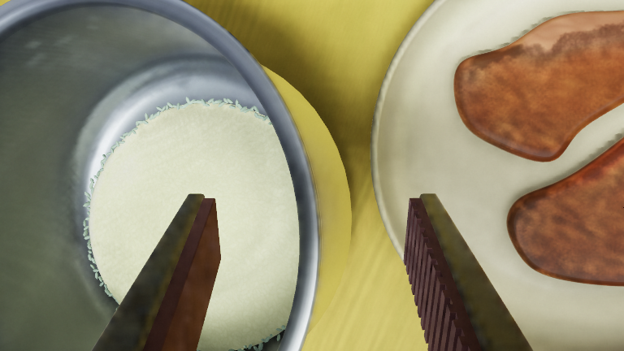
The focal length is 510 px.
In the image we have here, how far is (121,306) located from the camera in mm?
92

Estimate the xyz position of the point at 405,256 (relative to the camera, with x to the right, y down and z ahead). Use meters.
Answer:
(0.025, 0.022, 0.136)

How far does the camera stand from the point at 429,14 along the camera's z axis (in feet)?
0.83

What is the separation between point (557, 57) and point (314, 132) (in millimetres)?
126

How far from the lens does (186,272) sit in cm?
10.2

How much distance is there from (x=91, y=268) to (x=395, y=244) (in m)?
0.20

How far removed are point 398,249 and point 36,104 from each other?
0.21 meters

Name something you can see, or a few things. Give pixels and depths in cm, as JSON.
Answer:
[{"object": "reddish-brown steak", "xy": [526, 103], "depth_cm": 25.7}]

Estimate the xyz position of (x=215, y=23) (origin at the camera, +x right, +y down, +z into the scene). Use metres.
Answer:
(-0.036, -0.057, 0.192)

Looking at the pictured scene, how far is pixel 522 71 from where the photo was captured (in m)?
0.26

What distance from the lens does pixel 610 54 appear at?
24.6 cm

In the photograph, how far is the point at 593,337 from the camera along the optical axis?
0.25 meters

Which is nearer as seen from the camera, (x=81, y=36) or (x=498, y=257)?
(x=81, y=36)

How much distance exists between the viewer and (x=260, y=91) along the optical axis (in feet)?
0.61

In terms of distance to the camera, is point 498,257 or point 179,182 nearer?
point 498,257

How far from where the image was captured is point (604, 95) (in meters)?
0.25

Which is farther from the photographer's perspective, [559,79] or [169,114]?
[169,114]

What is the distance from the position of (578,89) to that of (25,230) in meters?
0.31
